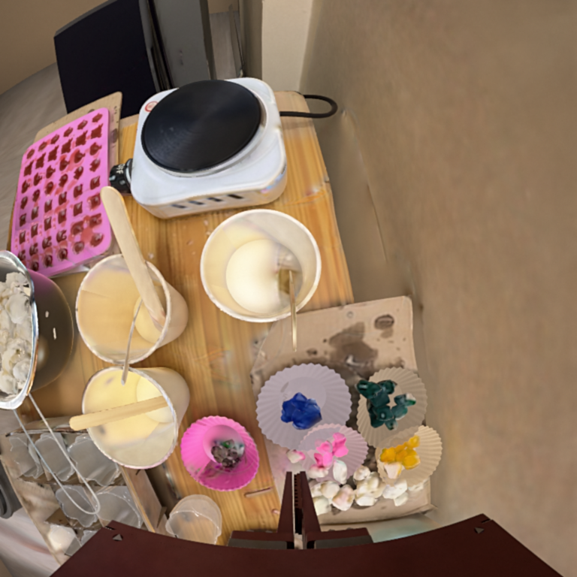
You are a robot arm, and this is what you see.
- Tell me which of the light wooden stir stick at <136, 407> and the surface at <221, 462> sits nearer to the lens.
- The light wooden stir stick at <136, 407>.
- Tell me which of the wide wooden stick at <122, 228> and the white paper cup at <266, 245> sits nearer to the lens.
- The wide wooden stick.
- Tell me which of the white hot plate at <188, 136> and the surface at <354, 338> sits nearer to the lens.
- The white hot plate at <188, 136>.
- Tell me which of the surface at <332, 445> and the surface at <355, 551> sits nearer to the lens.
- The surface at <355, 551>.
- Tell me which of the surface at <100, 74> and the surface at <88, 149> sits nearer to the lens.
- The surface at <88, 149>.
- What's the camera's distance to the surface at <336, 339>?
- 27.2 cm.
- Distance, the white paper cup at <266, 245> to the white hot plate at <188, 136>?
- 12.8 cm.
